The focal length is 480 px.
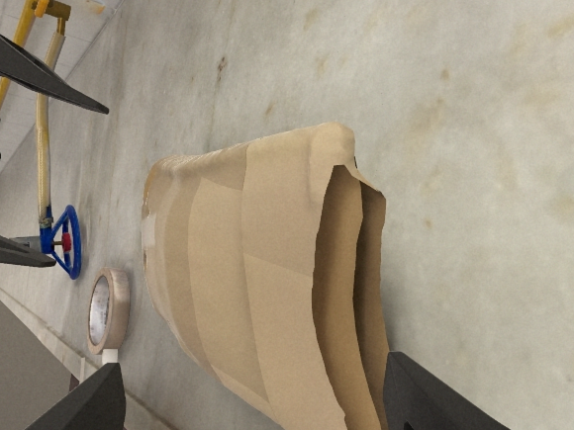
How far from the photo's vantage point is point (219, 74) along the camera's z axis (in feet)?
1.347

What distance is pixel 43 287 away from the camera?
945mm

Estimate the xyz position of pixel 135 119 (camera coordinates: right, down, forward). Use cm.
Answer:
(-19.1, -12.1, 59.4)

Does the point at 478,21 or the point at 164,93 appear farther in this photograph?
the point at 164,93

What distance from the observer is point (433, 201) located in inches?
8.40

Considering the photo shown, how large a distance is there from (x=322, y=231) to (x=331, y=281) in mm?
17

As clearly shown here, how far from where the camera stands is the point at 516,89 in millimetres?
191

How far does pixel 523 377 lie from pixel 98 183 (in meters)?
0.646

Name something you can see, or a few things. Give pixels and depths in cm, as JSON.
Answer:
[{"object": "brown paper packaging", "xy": [200, 262], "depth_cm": 20.7}, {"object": "folded brown paper", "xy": [302, 233], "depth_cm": 14.8}, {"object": "beige tape roll", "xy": [110, 282], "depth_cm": 51.0}]

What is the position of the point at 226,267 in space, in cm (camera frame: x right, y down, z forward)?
(-2.4, 2.1, 19.1)

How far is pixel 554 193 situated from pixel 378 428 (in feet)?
0.331

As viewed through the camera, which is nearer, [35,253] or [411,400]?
[411,400]

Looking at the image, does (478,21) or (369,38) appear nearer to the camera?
(478,21)

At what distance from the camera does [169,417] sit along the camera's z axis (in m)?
0.391

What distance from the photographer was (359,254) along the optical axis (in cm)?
16.4

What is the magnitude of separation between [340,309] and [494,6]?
14.1 centimetres

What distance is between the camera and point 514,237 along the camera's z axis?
0.183 meters

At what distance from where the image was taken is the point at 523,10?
19.3 centimetres
